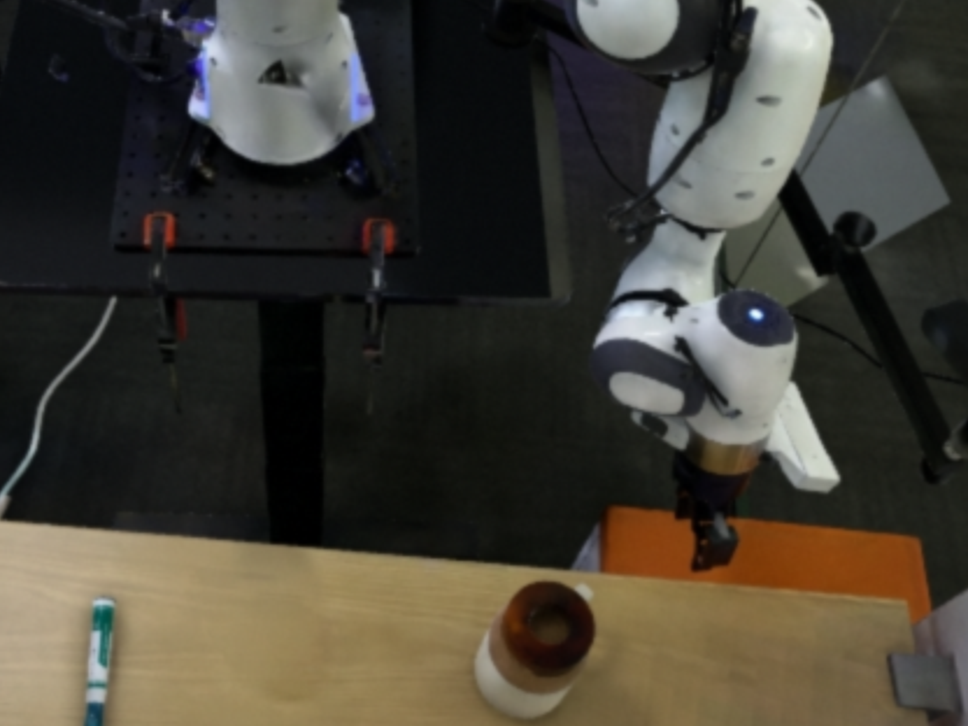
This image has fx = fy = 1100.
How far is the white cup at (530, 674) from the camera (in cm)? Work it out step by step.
Real span ≈ 8.3 cm
Opposite edges: (481, 642), (563, 695)
Span in pixels = √((563 - 481)² + (695 - 642)²) = 98 px
Distance = focal length × real span / span in pixels = 1100 × 8.3 / 98 = 93.2 cm
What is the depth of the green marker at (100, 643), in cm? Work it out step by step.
Real span ≈ 9.4 cm
Opposite edges: (94, 702), (105, 598)
Span in pixels = √((105 - 94)² + (702 - 598)²) = 105 px
Distance = focal length × real span / span in pixels = 1100 × 9.4 / 105 = 98.5 cm
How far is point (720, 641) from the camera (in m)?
1.057
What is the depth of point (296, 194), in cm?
111.6
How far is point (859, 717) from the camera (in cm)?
102.9
